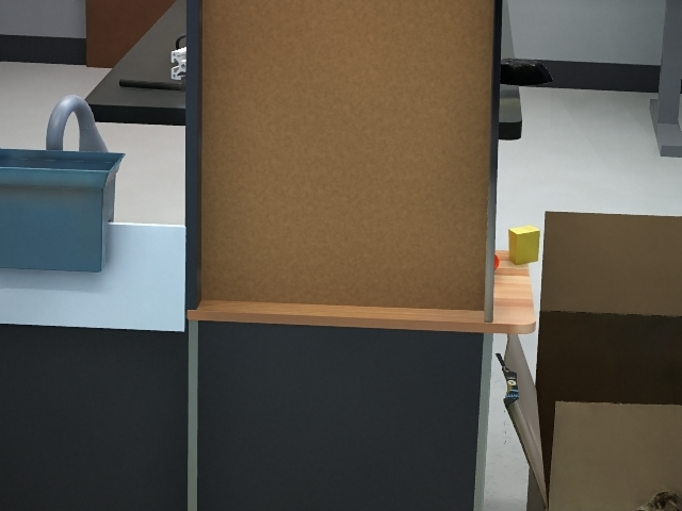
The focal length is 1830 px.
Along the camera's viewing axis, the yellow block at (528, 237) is 2.28 m out.
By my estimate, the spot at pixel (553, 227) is 2.84 m from the camera.
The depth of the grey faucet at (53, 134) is 2.10 m.
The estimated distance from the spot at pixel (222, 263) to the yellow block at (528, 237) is 0.41 m.
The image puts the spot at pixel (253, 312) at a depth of 2.08 m.
